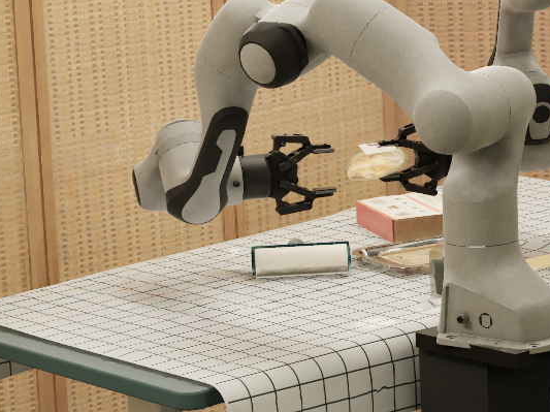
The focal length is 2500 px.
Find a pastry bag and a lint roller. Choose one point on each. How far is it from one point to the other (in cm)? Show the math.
Pastry bag: at (368, 159), depth ≈ 421.5 cm
Lint roller: at (298, 261), depth ≈ 416.3 cm
Gap in the image plane ≈ 20.9 cm
Depth gap = 421.5 − 416.3 = 5.2 cm
Straight-line distance = √(gap in the image plane² + depth gap²) = √(20.9² + 5.2²) = 21.5 cm
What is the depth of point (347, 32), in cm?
366.5
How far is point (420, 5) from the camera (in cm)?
526.4
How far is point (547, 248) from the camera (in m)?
4.291
